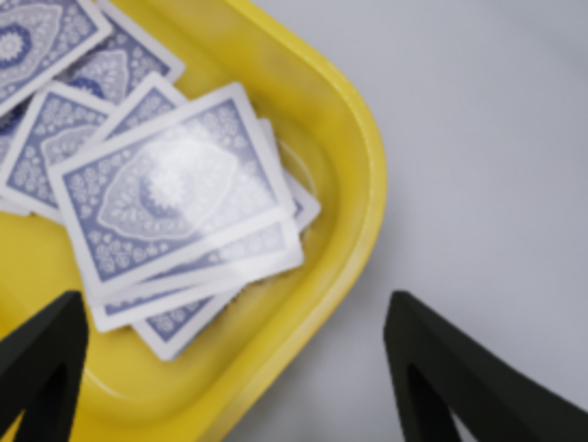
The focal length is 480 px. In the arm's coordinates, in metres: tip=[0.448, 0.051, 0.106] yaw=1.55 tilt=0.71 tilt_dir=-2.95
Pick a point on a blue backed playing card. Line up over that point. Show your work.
Blue backed playing card: at (175, 197)
Spot straight below the gripper: (274, 288)
Gap right in the image ≈ -0.037 m
Gap up in the image ≈ 0.035 m
Image right, in the arm's axes = (cos(yaw), sin(yaw)) = (cos(1.55), sin(1.55)) = (0.021, 1.000)
Image up, in the arm's axes = (-sin(yaw), cos(yaw)) = (-1.000, 0.021)
Move = gap right × image right + gap up × image up = -0.037 × (0.021, 1.000) + 0.035 × (-1.000, 0.021) = (-0.036, -0.036) m
Target = tip + move = (0.448, 0.051) + (-0.036, -0.036) = (0.412, 0.015) m
Distance to move = √((-0.036)² + (-0.036)²) = 0.051 m
Lined up before the move (within 0.02 m)? 0.051 ≥ 0.02, so no
